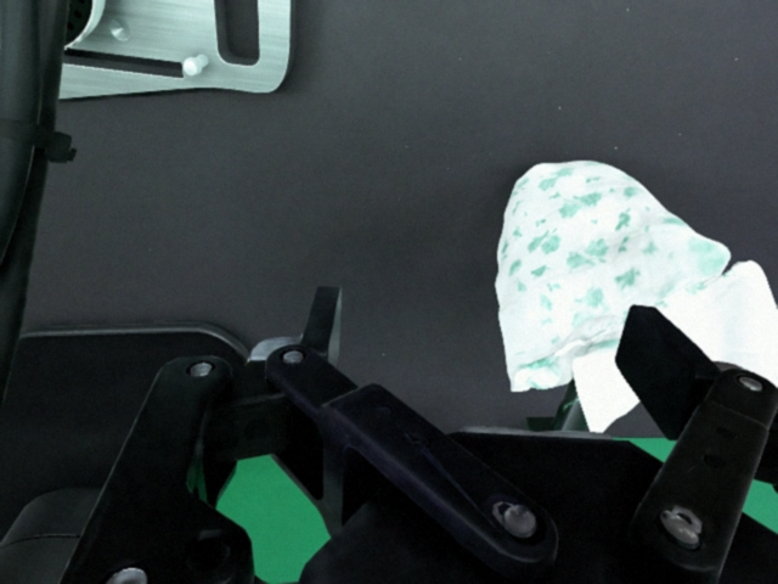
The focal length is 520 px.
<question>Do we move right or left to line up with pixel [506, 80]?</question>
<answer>Easy: right.</answer>
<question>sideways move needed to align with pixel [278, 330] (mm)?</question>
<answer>137 mm left to line up with pixel [278, 330].</answer>
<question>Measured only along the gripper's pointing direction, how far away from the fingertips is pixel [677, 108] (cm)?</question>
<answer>It's 24.3 cm.</answer>
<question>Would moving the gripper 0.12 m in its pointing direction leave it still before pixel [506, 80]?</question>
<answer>Yes</answer>
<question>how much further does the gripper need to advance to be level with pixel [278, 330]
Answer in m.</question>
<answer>0.295 m.</answer>
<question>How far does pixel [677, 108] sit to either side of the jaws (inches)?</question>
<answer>That's 7.2 in right.</answer>
